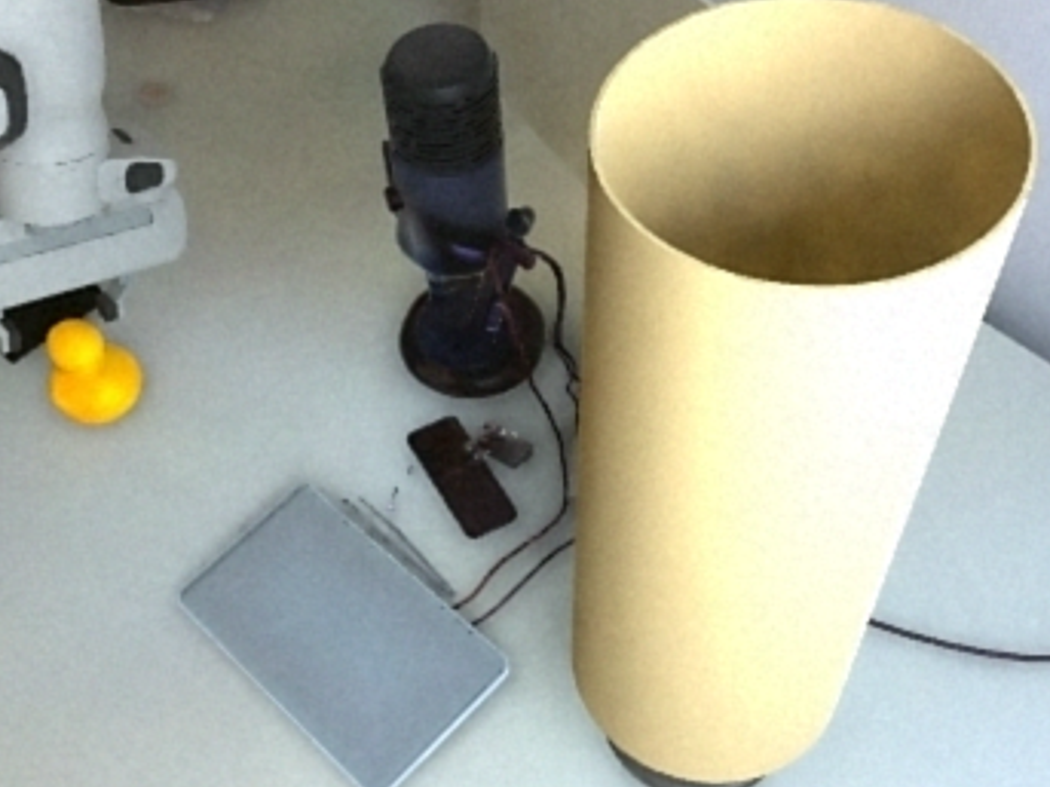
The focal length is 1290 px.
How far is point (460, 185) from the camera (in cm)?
80.3
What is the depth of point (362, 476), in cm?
94.2
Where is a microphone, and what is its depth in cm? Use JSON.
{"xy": [448, 114], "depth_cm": 75.8}
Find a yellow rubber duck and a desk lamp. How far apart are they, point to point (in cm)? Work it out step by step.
Yellow rubber duck: pixel (96, 381), depth ≈ 98.7 cm
Desk lamp: pixel (785, 289), depth ≈ 38.0 cm
Offset in the image plane ≈ 33.3 cm
Depth offset = 98.7 − 38.0 = 60.7 cm
Total distance = √(offset in the image plane² + depth offset²) = √(33.3² + 60.7²) = 69.2 cm
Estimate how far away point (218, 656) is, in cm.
87.3
